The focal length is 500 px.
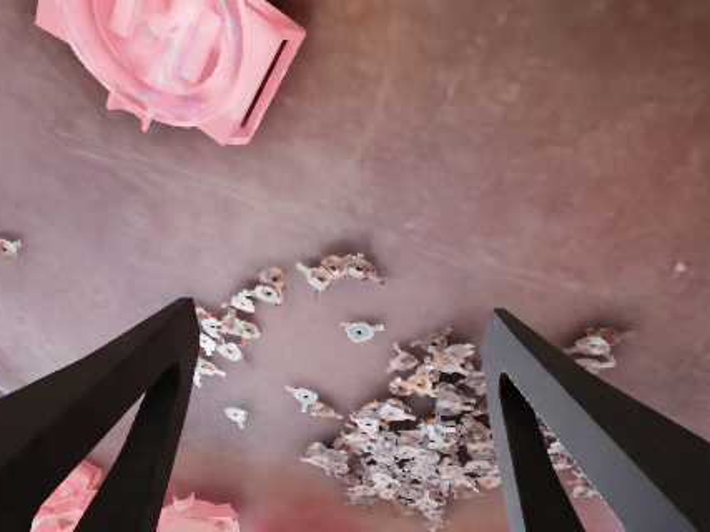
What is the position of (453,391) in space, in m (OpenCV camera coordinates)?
(0.036, 0.047, 0.186)

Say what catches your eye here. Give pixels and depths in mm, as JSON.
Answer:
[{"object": "small metal fastener", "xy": [393, 361], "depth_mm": 184}]

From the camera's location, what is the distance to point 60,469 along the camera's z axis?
0.066 meters

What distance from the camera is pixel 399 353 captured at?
7.09 inches

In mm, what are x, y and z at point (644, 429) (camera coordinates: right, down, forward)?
(39, 22, 67)

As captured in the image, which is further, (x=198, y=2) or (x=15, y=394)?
(x=198, y=2)

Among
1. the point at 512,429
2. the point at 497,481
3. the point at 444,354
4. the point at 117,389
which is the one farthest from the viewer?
the point at 497,481

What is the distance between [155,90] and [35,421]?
9.5cm

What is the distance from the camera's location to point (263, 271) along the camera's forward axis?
6.62 inches

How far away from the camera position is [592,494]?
19.8cm

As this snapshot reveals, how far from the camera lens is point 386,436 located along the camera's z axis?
0.215 metres

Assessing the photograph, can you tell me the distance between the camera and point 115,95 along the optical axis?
0.413 ft

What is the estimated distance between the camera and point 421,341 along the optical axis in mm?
176

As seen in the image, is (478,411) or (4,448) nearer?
(4,448)

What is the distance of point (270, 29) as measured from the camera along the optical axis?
11.0 centimetres

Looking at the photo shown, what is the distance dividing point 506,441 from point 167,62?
12.0cm

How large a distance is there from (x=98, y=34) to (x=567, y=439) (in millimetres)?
136

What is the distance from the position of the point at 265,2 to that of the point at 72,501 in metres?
0.304
